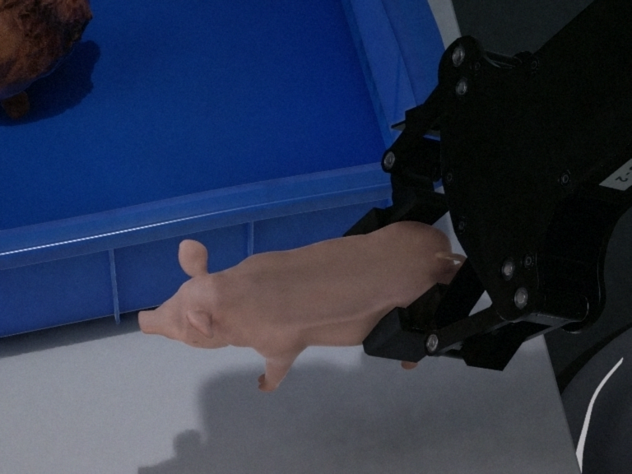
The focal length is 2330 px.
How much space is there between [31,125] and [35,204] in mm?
34

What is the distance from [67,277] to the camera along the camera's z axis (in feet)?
2.57

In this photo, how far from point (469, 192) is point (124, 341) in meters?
0.20

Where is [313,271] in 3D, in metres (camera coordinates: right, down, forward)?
(-0.001, 0.010, 0.677)

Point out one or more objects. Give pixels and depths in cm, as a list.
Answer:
- pink pig figurine [310,311]: 67.6 cm

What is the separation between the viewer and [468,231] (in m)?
0.65

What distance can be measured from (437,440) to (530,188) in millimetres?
187

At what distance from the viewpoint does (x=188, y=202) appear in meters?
0.76

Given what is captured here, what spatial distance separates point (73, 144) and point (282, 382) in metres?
0.12

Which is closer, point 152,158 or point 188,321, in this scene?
point 188,321

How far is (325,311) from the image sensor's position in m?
0.68

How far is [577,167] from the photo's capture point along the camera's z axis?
0.62 m

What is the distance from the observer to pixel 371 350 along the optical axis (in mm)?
683

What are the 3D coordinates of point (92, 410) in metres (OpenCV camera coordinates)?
(-0.077, 0.059, 0.800)

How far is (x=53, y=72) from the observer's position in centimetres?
86.5

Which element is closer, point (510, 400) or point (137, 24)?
point (510, 400)

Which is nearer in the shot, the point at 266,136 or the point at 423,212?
the point at 423,212

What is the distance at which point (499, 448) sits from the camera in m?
0.80
